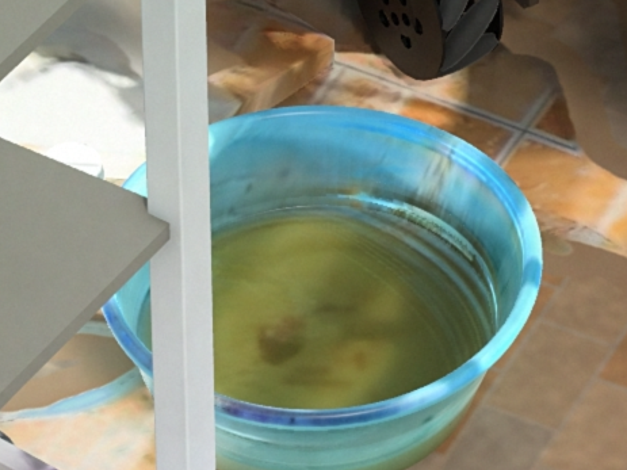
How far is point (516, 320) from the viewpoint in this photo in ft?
14.014

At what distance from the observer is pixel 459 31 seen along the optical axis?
15.006 feet

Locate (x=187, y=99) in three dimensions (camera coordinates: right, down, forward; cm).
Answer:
(-8.5, -9.1, 357.8)

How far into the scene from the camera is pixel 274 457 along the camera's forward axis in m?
4.272

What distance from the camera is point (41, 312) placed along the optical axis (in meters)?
3.592

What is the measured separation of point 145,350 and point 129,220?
0.602m

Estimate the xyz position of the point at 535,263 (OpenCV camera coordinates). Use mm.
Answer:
(181, 23, 4316)

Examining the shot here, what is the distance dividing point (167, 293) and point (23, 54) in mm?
378

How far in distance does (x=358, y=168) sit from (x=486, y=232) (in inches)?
5.33

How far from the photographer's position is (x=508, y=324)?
168.03 inches

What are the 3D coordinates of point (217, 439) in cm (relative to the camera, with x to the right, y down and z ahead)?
(-7.8, 16.5, 428.3)

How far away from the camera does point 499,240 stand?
14.428 ft

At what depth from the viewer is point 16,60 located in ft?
11.041

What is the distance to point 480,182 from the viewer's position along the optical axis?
14.478 ft

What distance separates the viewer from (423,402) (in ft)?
13.835

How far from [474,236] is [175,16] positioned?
953mm

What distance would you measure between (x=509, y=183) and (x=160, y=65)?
87.3 centimetres
